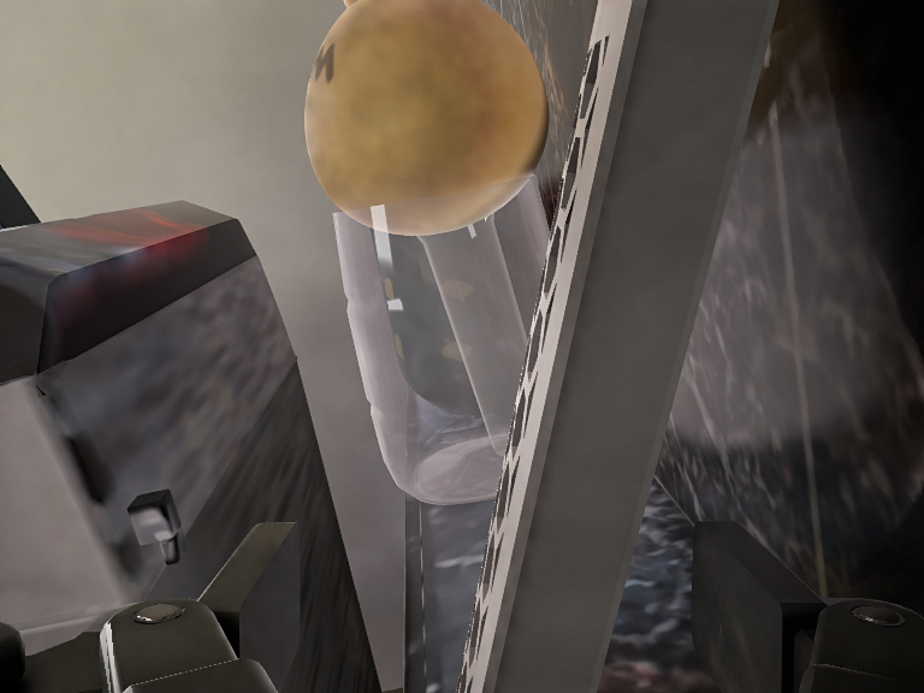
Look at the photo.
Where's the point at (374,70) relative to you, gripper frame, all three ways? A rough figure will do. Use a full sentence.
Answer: The point at (374,70) is 2 inches to the left, 6 inches up and 9 inches forward.
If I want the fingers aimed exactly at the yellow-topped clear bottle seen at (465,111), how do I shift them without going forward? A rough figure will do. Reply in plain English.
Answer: 0 inches to the left and 5 inches up, then it's aligned.
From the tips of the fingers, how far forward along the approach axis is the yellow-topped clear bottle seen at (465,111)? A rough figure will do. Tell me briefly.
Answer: Something like 9 inches.
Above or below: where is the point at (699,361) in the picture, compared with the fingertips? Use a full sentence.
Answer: In the picture, the point at (699,361) is above the fingertips.
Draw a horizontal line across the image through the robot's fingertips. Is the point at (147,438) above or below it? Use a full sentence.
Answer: In the image, the point at (147,438) is above the robot's fingertips.
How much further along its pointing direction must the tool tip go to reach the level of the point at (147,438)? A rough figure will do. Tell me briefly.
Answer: About 15 inches.
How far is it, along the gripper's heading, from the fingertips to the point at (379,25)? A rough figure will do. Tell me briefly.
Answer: About 9 inches, forward only.
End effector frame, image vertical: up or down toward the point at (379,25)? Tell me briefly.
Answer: Up from the camera's view.
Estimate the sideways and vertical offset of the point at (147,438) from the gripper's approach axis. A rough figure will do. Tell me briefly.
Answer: You'd move 8 inches to the left and 2 inches down.
